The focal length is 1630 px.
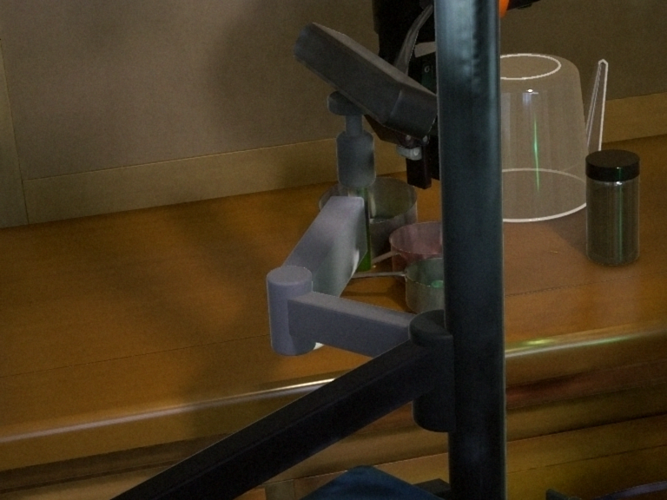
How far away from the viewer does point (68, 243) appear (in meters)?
1.458

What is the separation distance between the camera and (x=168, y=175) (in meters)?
1.516

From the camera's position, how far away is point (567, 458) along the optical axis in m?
1.310

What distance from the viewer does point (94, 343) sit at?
1265 millimetres

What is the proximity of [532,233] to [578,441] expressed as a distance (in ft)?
0.638

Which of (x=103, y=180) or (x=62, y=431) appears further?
(x=103, y=180)

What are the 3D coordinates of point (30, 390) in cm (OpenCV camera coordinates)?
(-22.3, 10.3, 119.9)

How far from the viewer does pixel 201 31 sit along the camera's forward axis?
4.870 ft

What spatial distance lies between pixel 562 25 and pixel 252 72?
30.2 centimetres

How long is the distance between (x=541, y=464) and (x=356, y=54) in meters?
0.412

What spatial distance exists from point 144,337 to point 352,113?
294mm

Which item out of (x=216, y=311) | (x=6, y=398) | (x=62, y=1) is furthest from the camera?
(x=62, y=1)

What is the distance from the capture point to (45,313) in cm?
132.2

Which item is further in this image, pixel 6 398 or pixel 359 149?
pixel 6 398

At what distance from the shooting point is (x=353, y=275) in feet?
4.202

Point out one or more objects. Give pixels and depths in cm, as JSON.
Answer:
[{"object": "jar", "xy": [606, 240], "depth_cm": 132.2}]

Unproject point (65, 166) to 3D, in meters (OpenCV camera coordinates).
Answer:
(-0.246, -0.077, 1.496)

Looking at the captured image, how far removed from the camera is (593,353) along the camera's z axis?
122.6 cm
